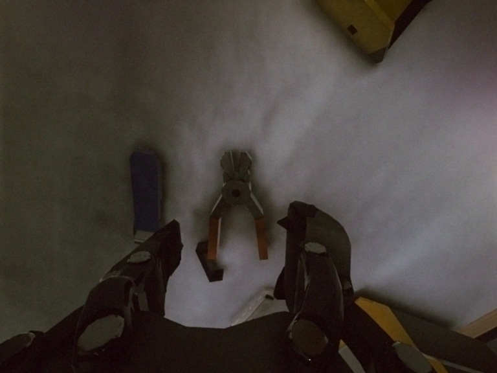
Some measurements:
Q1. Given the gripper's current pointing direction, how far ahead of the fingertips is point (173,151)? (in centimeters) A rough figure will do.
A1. 1 cm.

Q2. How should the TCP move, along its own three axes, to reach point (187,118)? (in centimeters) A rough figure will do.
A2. 3 cm left, then 8 cm up, then 1 cm forward.

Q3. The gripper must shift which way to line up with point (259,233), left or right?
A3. Right.

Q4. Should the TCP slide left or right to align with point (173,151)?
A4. Left.

